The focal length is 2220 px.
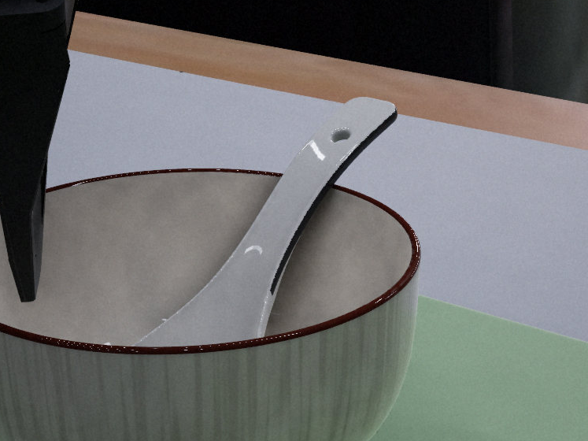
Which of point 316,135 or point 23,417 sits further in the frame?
point 316,135

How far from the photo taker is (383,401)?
52.0 centimetres

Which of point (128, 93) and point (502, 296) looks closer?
point (502, 296)

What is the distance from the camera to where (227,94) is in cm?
89.0

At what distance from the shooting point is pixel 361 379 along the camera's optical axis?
1.662 feet

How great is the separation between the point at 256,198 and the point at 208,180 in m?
0.01

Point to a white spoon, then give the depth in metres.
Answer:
(250, 273), 0.565 metres

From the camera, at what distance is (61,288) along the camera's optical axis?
1.911ft

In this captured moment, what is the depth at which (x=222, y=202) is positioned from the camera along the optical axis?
0.59m

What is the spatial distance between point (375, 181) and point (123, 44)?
0.861 feet

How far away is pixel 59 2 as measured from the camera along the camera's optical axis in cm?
47.3

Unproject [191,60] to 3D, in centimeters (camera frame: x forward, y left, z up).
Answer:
(100.1, 4.6, 7.2)

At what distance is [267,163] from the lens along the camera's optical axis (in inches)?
32.11

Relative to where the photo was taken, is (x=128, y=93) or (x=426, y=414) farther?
(x=128, y=93)

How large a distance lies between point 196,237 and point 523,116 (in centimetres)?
35.4

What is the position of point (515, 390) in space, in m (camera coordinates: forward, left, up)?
(0.607, -0.061, -0.047)

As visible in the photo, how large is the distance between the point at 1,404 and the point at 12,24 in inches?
3.53

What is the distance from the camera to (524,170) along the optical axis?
80.3 cm
